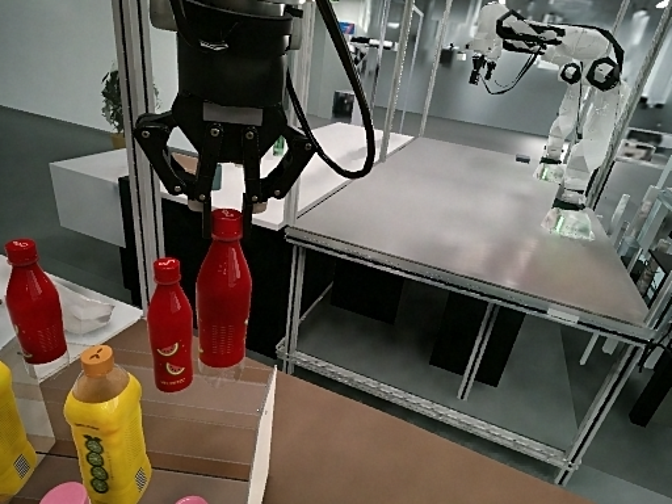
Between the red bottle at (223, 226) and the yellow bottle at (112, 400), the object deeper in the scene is the yellow bottle.
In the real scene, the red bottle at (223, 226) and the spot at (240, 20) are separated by 165 millimetres, point to point.
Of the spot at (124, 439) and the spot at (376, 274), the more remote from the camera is the spot at (376, 274).
